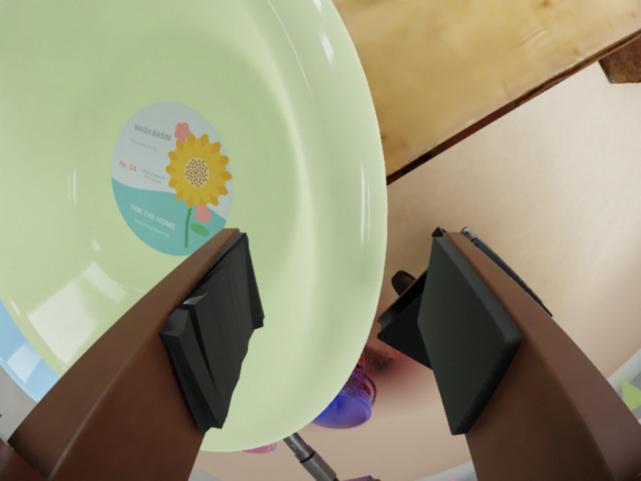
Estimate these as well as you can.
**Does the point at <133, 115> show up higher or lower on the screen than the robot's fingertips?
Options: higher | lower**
higher

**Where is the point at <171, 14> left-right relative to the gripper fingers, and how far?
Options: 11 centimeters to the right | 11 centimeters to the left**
11 centimeters to the left

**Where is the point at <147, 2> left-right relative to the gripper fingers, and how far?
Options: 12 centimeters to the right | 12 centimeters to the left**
12 centimeters to the left

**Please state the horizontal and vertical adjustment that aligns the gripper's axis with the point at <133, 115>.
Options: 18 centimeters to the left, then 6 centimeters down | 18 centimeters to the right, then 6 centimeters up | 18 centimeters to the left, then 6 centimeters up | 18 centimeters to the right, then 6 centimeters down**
18 centimeters to the left, then 6 centimeters up

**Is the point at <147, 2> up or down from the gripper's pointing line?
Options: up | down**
up

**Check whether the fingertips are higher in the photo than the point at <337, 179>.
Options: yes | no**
no

